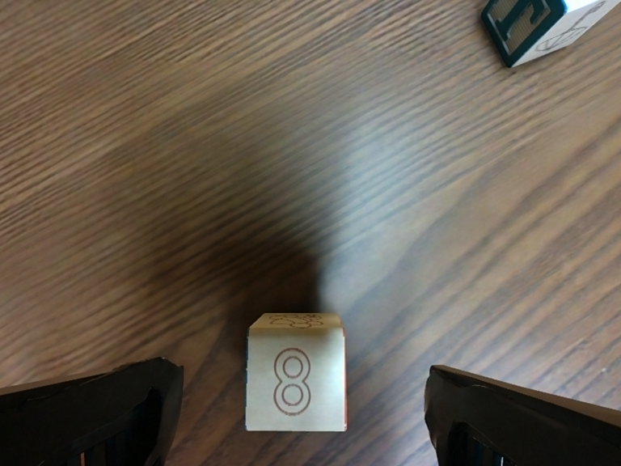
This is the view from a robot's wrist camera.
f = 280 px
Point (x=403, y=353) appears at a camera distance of 4.5 inches.
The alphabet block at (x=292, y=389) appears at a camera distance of 3.3 inches.
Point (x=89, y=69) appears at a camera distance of 5.1 inches.
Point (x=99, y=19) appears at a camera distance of 5.2 inches.
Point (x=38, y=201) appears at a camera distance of 4.9 inches.
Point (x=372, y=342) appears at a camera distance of 4.5 inches.
